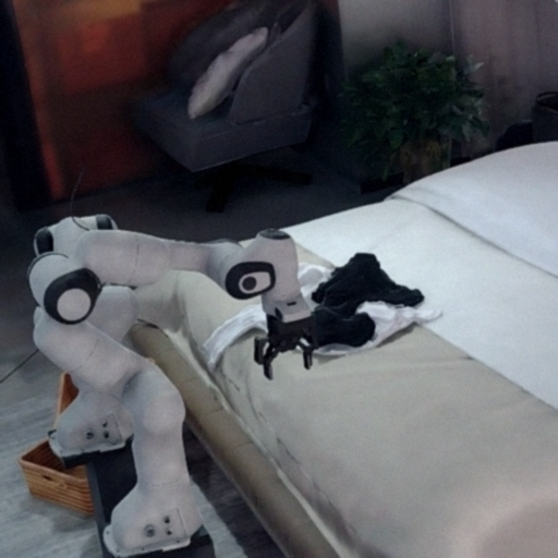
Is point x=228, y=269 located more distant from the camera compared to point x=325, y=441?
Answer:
No
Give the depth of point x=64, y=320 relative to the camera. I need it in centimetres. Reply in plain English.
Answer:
Depth: 292cm.
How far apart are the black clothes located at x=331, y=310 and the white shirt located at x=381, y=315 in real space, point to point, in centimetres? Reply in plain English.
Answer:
It comes to 14cm.
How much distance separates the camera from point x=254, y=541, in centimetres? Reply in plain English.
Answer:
Around 403cm.
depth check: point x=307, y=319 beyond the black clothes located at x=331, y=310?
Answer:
No
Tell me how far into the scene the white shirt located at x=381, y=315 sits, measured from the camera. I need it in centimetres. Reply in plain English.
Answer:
Estimated at 401cm.
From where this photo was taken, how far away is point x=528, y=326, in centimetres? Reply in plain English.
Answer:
391cm.
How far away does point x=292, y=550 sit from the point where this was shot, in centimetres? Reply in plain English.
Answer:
Estimated at 362cm.
